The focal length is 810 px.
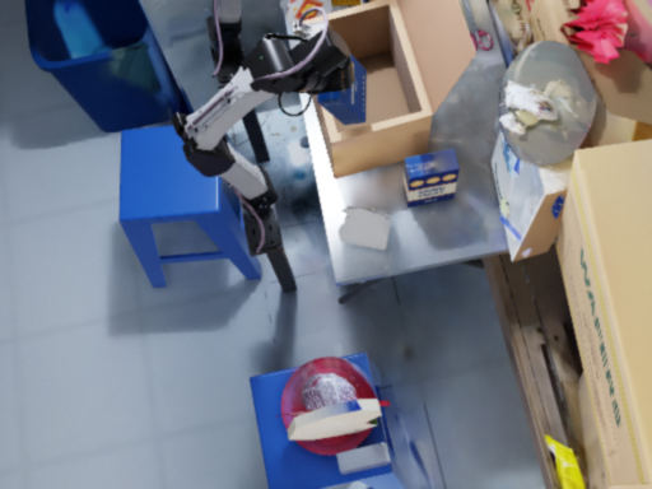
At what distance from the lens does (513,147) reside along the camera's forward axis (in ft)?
4.990

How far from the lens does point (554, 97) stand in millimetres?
1549

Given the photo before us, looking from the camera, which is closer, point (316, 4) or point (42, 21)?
point (316, 4)

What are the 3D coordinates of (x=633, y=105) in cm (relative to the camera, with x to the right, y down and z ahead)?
(59.0, -26.7, 155.7)

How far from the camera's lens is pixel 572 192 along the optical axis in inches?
53.06

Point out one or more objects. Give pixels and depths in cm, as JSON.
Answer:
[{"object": "blue stool", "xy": [158, 170], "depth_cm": 216.0}, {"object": "red paper fan", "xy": [600, 49], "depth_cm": 155.3}, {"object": "shallow dish", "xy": [310, 368], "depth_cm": 192.6}, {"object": "dark blue carton", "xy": [439, 180], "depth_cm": 177.8}, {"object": "small white tuft", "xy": [508, 122], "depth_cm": 152.2}, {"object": "cream slab", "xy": [321, 420], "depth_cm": 162.5}]

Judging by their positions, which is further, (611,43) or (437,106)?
(437,106)

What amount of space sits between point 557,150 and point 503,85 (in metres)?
0.167

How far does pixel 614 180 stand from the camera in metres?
1.226

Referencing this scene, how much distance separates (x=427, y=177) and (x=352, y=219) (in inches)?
7.44

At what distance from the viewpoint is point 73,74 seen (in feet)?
7.770

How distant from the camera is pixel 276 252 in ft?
7.081

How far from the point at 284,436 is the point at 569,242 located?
32.15 inches

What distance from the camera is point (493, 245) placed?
6.082ft

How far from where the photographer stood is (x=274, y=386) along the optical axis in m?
1.931

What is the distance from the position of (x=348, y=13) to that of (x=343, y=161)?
337 mm

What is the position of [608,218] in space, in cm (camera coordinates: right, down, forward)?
(41.9, -3.9, 120.7)

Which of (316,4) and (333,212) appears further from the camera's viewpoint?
(316,4)
